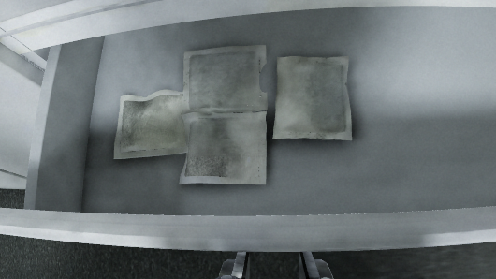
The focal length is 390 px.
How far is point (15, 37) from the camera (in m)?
0.274
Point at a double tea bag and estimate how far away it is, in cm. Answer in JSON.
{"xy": [215, 101], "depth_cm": 33.6}
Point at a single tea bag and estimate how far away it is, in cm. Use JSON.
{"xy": [316, 108], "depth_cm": 31.6}
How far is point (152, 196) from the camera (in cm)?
33.1
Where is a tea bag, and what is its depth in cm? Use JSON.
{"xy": [140, 120], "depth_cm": 34.2}
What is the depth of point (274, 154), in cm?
32.2
